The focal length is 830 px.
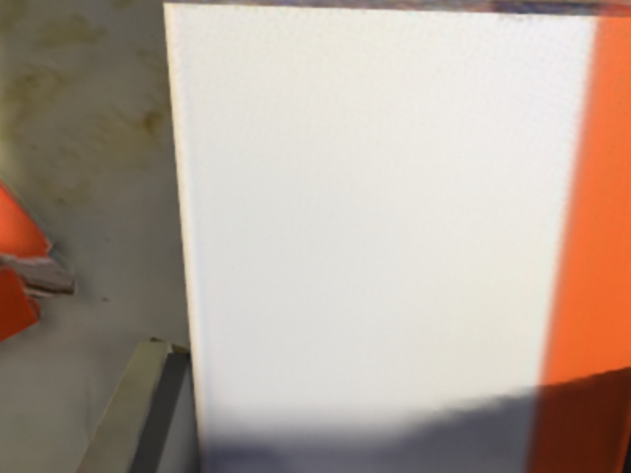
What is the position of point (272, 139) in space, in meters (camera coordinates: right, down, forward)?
(-0.005, -0.011, 0.093)

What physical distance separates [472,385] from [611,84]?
0.142 ft

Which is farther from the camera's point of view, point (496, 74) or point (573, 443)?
point (573, 443)

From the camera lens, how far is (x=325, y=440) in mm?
115

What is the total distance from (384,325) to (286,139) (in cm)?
2.8

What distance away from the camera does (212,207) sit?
98 mm

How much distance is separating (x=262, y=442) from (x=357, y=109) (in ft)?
0.17

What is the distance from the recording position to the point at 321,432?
114mm

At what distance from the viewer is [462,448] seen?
0.11m

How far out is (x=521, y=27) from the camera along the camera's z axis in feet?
0.28

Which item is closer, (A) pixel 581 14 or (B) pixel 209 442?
(A) pixel 581 14

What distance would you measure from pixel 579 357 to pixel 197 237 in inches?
1.99

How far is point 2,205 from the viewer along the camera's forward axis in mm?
153

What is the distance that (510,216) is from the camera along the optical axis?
9.6 cm

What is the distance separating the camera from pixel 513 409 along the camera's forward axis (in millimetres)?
110

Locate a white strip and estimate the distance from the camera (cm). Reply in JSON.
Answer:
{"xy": [480, 183], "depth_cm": 9.4}

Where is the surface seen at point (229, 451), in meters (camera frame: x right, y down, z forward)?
(-0.012, 0.030, 0.117)
